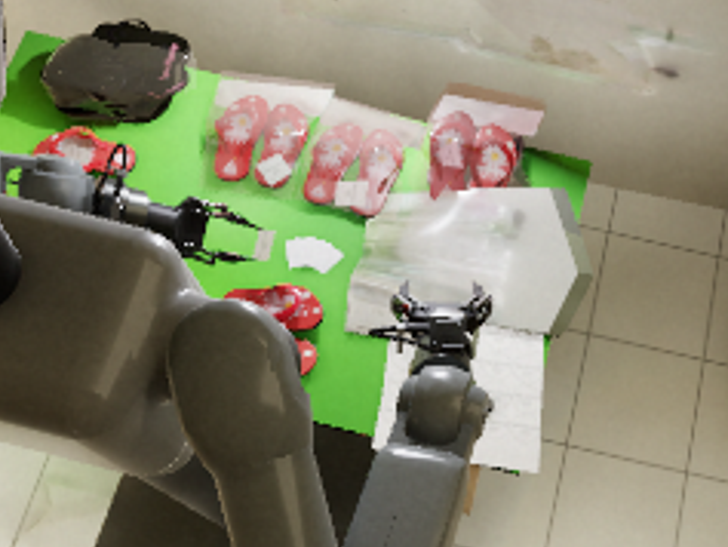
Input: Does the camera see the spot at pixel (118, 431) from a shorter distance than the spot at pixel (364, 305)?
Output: yes
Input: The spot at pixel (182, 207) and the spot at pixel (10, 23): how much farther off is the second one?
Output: 1.13 m
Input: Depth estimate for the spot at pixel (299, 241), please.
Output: 1.48 m
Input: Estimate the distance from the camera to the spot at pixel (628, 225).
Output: 2.26 m
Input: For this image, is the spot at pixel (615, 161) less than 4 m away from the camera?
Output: yes
